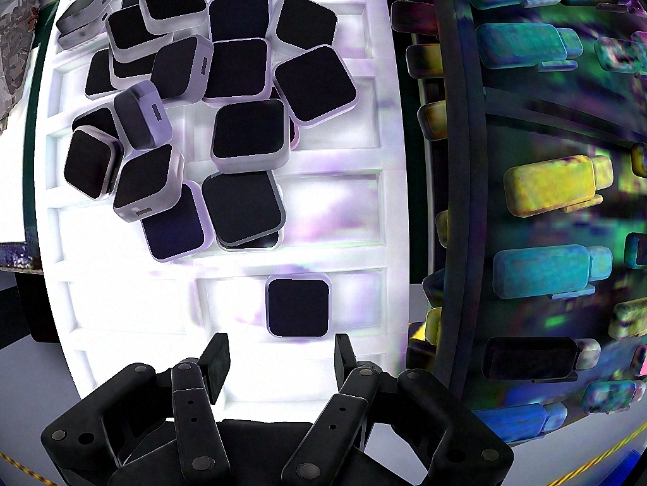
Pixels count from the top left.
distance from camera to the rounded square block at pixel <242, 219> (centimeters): 18.5
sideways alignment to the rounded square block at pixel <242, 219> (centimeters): 2.5 left
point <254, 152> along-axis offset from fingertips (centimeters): 2.0
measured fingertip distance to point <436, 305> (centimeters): 11.1
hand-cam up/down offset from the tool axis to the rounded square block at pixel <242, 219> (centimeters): 6.7 up
